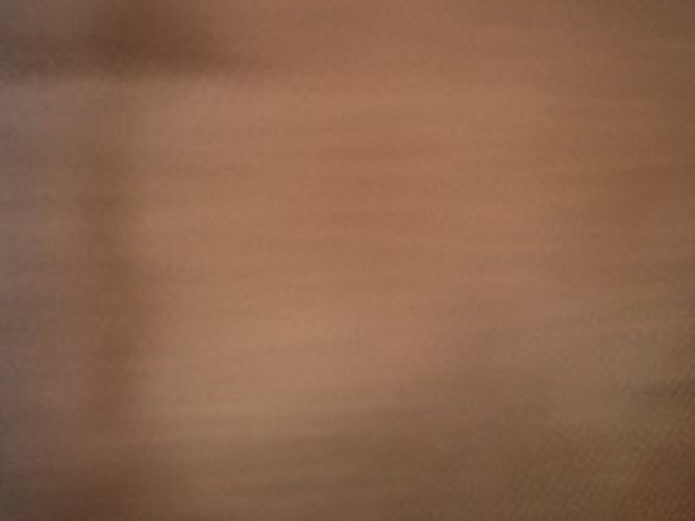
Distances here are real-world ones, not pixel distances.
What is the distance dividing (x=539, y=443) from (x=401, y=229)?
3.8cm

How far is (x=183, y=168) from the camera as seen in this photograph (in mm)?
114

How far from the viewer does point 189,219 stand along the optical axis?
0.381 ft

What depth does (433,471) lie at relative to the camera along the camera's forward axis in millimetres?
135

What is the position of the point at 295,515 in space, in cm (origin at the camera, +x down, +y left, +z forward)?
(3.3, 0.7, 13.1)

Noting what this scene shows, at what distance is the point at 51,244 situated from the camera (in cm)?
11.2

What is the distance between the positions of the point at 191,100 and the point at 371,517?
6.0cm

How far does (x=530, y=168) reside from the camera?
12.8cm

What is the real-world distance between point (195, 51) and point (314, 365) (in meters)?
0.04

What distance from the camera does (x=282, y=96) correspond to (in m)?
0.12

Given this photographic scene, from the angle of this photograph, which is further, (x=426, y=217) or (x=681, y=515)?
(x=681, y=515)

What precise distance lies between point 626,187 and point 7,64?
79mm

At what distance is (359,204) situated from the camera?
12.2 centimetres

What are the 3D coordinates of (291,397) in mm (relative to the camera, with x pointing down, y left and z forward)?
(17, 7, 126)

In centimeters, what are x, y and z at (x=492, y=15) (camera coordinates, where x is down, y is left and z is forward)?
(-3.0, -1.8, 12.1)

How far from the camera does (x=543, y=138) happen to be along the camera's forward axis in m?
0.13

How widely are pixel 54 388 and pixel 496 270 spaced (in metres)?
0.06

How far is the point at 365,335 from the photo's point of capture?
12.7cm

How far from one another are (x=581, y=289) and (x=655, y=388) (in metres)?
0.02

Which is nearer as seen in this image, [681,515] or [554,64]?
[554,64]

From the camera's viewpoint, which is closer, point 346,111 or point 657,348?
point 346,111
